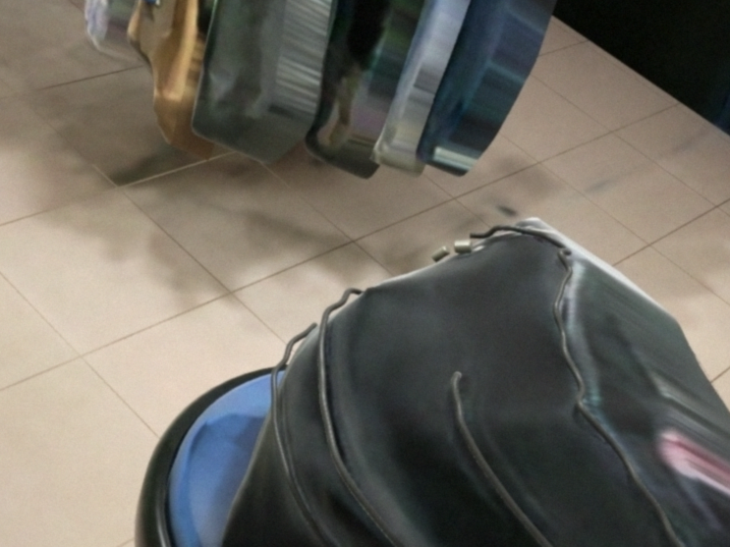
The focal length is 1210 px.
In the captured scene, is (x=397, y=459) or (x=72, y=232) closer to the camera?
(x=397, y=459)

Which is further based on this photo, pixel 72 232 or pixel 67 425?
pixel 72 232

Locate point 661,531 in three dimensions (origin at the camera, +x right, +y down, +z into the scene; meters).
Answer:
(0.151, 0.132, 0.614)

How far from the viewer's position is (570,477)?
0.616 m

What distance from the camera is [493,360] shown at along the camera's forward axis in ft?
2.151

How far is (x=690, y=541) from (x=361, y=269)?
1615mm

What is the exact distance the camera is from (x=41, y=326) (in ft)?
6.113

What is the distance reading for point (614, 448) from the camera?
2.056 ft

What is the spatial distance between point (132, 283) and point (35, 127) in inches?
17.42

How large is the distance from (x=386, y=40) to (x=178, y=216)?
24.19 inches

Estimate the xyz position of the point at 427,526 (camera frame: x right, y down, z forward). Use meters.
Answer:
(0.033, 0.132, 0.625)

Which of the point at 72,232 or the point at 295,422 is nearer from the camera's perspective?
the point at 295,422

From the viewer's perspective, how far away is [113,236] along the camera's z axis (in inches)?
81.78

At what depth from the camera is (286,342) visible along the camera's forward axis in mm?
2003

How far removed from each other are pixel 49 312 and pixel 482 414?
138.4 cm

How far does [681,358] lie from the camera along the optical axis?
2.419 feet

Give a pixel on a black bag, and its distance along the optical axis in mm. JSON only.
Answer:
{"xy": [466, 480], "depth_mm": 619}

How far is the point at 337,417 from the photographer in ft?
2.129
